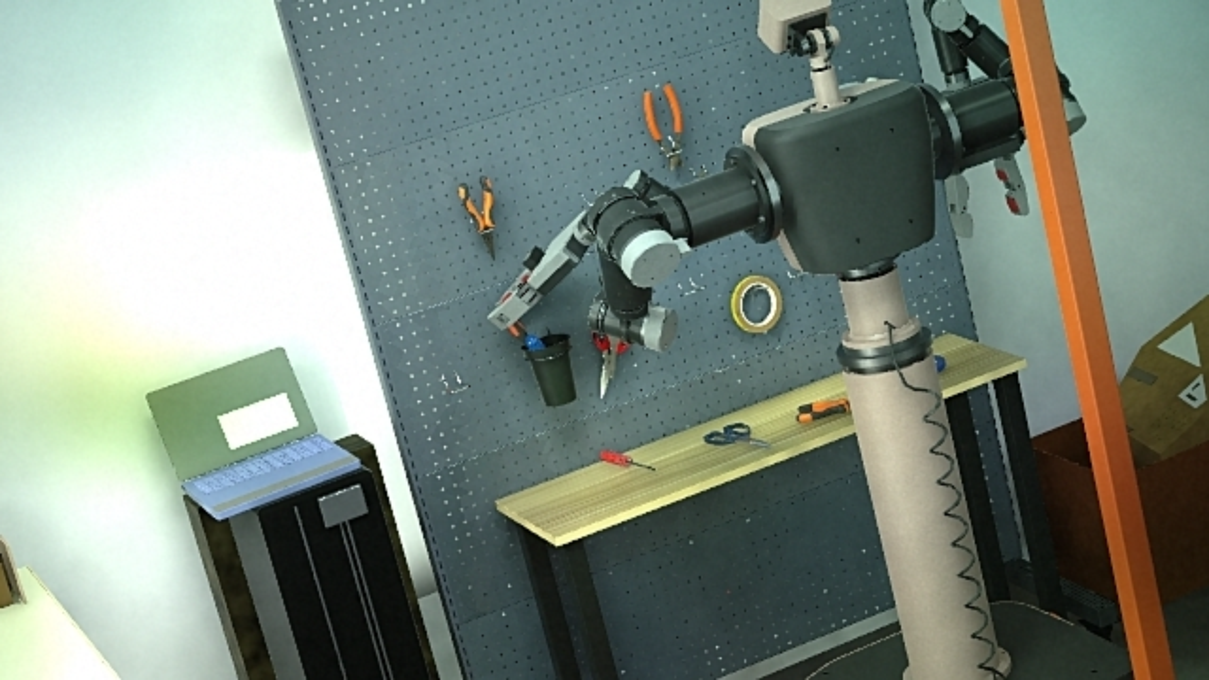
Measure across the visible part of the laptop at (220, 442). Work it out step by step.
Real size: about 26.8 cm
Edge pixels: (172, 461), (309, 409)
Apparent size = sqrt((309 - 172)^2 + (461 - 409)^2) = 147 px
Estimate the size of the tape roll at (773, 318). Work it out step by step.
Real size: about 10.7 cm
Edge pixels: (756, 275), (756, 331)
Apparent size = 331 - 275 = 56 px
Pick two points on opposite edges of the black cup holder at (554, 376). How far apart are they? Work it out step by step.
Real size: about 13.6 cm
Edge pixels: (545, 336), (553, 406)
Apparent size = sqrt((553 - 545)^2 + (406 - 336)^2) = 70 px
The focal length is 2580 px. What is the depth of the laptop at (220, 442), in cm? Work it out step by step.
Distance = focal length * real size / apparent size = 2580 * 26.8 / 147 = 470.4 cm
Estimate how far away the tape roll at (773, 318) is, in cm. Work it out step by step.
Distance = focal length * real size / apparent size = 2580 * 10.7 / 56 = 493.0 cm
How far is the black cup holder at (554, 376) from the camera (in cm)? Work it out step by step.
Distance = focal length * real size / apparent size = 2580 * 13.6 / 70 = 501.3 cm
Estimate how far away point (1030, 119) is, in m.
3.641
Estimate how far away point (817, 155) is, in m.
4.158
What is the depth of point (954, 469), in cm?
439.3
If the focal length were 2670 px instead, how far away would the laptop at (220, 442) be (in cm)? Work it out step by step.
Distance = focal length * real size / apparent size = 2670 * 26.8 / 147 = 486.8 cm
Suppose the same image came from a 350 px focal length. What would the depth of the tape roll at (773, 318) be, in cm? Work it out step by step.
Distance = focal length * real size / apparent size = 350 * 10.7 / 56 = 66.9 cm
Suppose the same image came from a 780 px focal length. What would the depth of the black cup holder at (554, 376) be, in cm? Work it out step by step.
Distance = focal length * real size / apparent size = 780 * 13.6 / 70 = 151.5 cm
